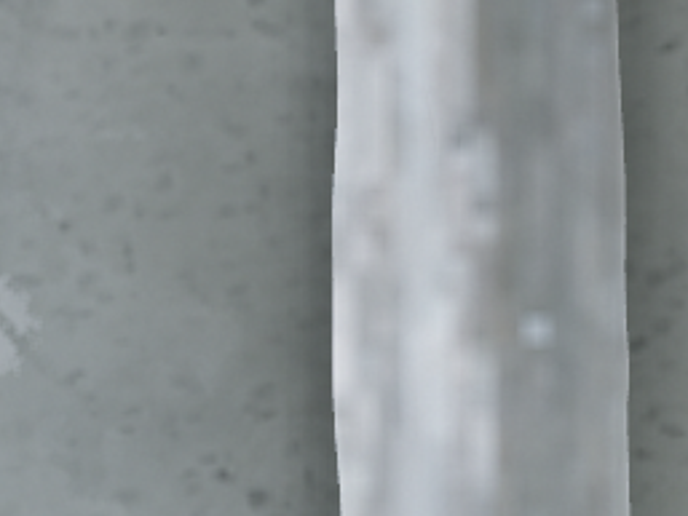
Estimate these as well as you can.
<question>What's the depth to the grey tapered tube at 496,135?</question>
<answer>6.4 inches from the camera.</answer>
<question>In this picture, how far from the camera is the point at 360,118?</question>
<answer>6.9 inches, roughly.</answer>
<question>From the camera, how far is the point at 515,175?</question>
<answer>About 6.3 inches from the camera.</answer>
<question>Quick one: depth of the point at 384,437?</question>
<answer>It's 6.6 inches away.</answer>
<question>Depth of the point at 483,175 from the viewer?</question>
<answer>Its depth is about 6.4 inches.</answer>
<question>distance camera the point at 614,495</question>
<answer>Its depth is about 6.5 inches.</answer>
